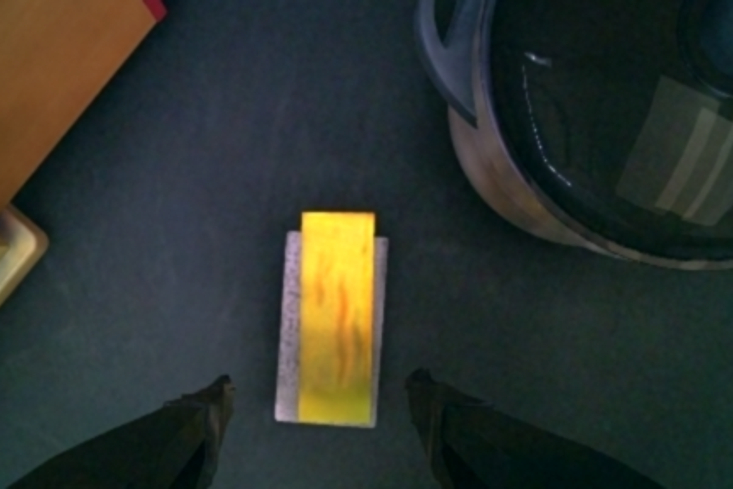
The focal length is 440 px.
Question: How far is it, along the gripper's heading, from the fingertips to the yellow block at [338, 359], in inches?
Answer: 0.4 inches

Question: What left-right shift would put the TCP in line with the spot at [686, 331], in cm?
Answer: Right: 14.9 centimetres

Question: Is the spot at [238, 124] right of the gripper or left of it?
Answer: Left

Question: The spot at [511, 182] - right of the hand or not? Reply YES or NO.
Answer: YES

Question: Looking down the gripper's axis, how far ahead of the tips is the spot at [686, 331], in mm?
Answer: 38 millimetres

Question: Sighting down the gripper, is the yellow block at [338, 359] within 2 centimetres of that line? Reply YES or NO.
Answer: YES

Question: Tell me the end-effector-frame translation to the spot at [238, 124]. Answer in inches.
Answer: Left: 1.3 inches; up: 3.1 inches; forward: 2.6 inches

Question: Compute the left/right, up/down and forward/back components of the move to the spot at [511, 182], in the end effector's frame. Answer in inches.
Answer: Right: 2.2 inches; up: 2.6 inches; forward: 0.3 inches

